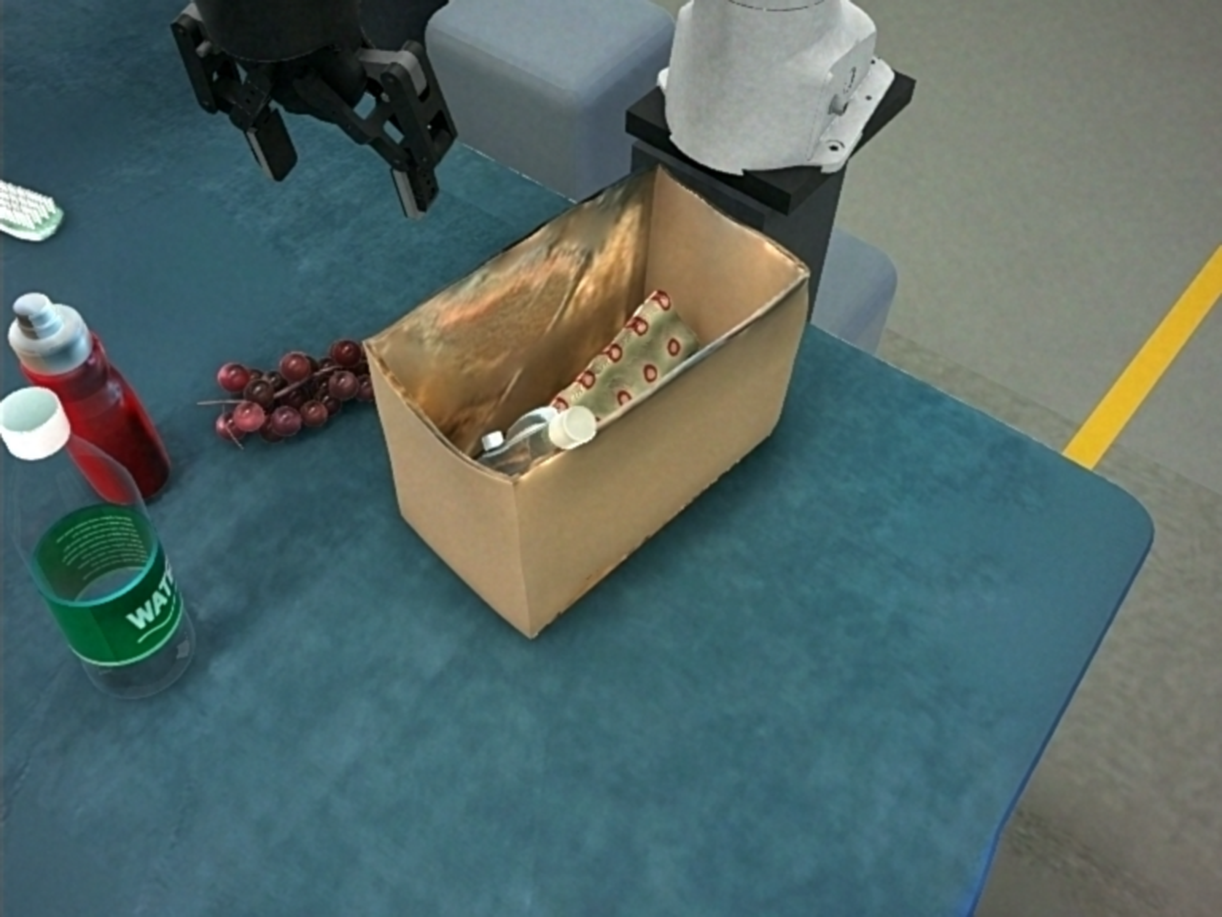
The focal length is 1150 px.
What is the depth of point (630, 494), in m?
0.697
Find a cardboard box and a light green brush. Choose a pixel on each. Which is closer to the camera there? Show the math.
Cardboard box: pixel (567, 282), depth ≈ 74.4 cm
Light green brush: pixel (23, 218), depth ≈ 89.7 cm
Depths: 74.4 < 89.7
Closer to the camera: cardboard box
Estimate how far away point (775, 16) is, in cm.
85.2
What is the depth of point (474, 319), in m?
0.693
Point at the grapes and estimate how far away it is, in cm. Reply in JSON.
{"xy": [256, 397], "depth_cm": 77.5}
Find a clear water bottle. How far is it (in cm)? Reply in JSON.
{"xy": [136, 634], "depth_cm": 61.8}
